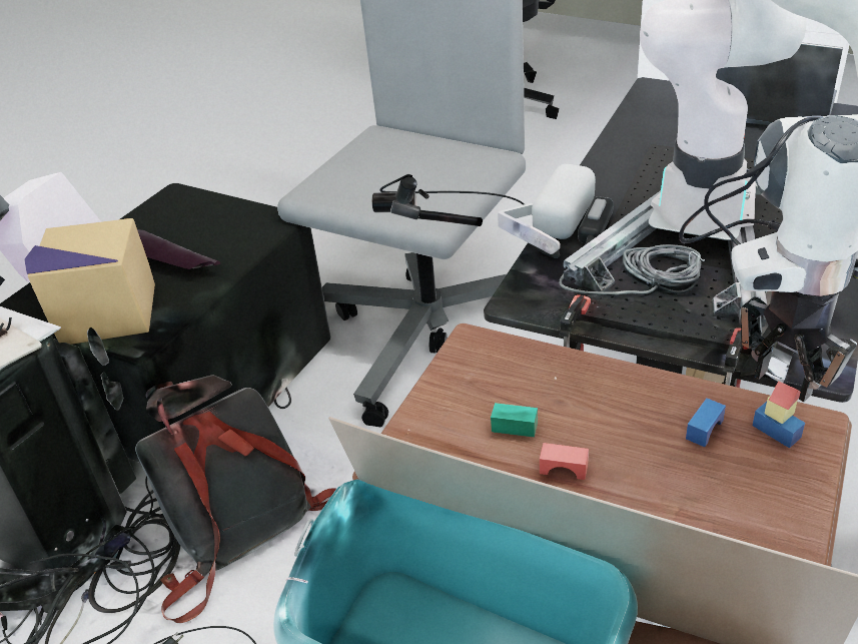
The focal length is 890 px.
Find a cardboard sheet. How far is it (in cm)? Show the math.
Pixel: (669, 562)
Opposite edges: (370, 484), (851, 628)
Apparent span = sqrt((851 - 370)^2 + (628 - 484)^2) = 502 px
Real span ≈ 58.0 cm
Distance = focal length * real span / apparent span = 890 * 58.0 / 502 = 102.8 cm
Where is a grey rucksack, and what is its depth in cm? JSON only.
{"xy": [240, 474], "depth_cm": 195.2}
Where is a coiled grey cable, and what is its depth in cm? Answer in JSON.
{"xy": [693, 263], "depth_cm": 151.3}
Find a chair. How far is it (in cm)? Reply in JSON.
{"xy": [432, 69], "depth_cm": 235.9}
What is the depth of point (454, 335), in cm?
138.1
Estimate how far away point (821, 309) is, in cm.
101.2
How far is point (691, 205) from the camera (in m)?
1.541
